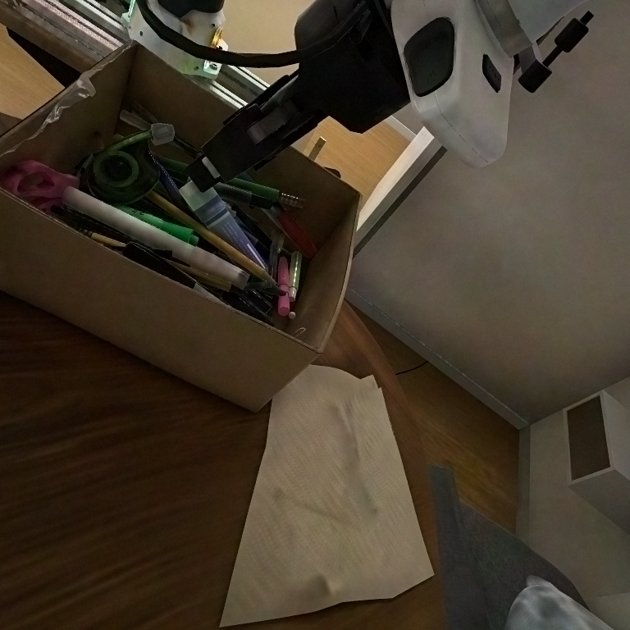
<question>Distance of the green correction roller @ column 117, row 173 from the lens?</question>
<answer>35.7 centimetres</answer>
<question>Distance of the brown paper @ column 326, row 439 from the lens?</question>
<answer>39.1 centimetres</answer>
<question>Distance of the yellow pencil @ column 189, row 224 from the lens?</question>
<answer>37.5 centimetres</answer>
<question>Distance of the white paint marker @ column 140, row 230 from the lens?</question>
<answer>34.2 centimetres</answer>
